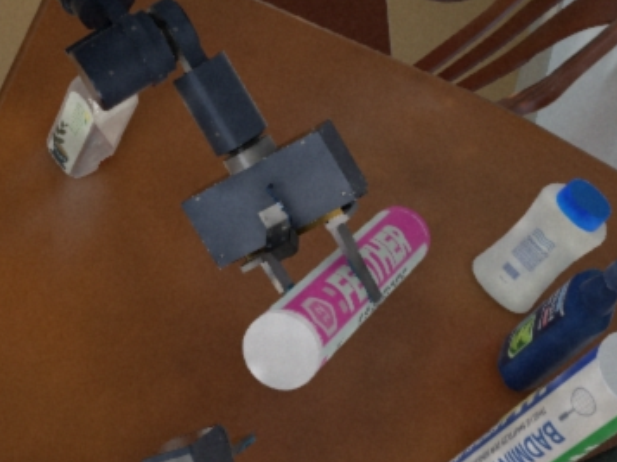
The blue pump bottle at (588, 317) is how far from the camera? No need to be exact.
5 ft
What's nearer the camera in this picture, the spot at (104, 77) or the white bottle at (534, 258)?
the spot at (104, 77)
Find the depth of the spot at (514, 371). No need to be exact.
6 ft
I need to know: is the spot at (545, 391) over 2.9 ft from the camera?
yes
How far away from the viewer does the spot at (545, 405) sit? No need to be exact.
5 ft
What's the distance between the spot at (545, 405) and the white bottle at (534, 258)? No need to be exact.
1 ft
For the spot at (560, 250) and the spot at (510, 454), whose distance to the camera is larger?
the spot at (560, 250)
